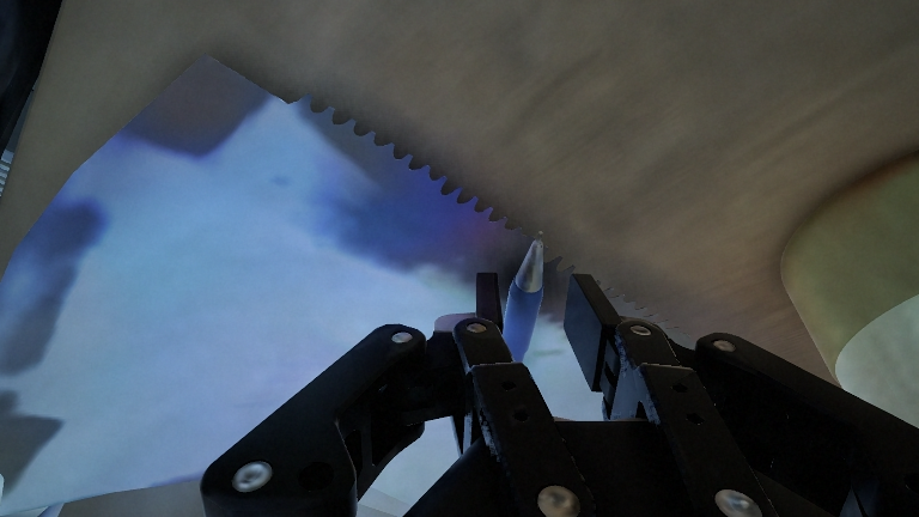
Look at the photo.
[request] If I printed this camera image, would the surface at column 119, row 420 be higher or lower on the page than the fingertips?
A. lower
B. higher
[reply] A
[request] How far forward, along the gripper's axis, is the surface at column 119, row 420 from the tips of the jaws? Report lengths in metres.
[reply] 0.008 m
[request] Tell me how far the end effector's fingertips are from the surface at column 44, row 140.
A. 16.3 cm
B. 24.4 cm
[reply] A
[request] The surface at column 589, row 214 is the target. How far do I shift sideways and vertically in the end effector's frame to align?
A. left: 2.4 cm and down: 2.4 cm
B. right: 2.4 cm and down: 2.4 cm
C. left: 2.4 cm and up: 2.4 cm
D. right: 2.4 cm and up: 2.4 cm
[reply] D
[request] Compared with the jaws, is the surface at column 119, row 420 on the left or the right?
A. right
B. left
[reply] B
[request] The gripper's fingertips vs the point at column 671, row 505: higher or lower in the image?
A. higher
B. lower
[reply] A
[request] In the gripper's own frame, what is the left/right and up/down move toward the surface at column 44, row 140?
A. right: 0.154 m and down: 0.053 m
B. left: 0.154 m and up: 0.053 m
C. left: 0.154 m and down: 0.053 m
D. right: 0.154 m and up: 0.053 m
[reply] B
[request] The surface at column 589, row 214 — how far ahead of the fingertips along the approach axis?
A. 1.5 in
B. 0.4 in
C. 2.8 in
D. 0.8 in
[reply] D
